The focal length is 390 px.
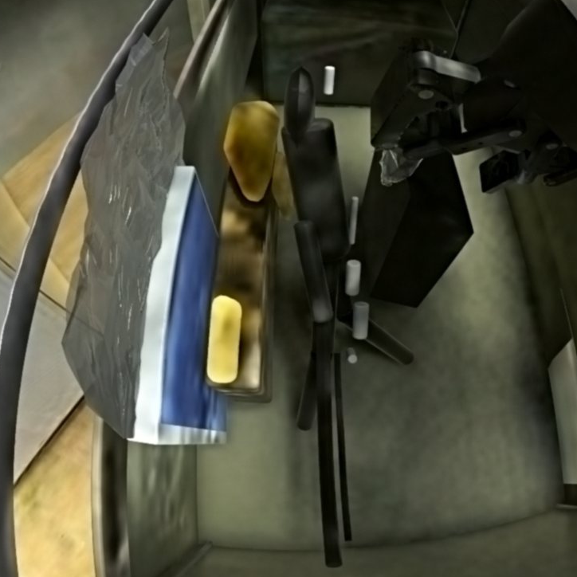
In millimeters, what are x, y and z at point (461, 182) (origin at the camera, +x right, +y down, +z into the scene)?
(196, -117, 398)

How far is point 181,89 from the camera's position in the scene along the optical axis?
229 mm

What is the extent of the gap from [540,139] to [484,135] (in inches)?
1.27

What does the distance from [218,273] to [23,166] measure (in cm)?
61.4

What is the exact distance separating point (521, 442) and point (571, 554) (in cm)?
14.7

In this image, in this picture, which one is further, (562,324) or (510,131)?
(562,324)

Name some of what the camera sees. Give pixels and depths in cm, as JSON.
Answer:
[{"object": "packaging", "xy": [143, 244], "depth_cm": 17.7}]

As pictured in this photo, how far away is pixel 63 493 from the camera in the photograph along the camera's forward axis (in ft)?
1.332

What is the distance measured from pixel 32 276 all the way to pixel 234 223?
0.175 metres

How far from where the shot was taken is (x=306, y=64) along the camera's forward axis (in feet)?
1.269

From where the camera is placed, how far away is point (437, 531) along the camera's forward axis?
0.270m

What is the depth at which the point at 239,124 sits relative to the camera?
10.83 inches

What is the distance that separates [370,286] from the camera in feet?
1.116

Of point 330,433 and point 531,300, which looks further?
point 531,300

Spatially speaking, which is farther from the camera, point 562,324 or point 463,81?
point 562,324

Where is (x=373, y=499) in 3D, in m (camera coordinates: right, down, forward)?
(0.061, 0.176, 0.286)

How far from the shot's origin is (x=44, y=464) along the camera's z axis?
1.375 ft

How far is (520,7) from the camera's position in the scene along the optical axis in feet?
0.950
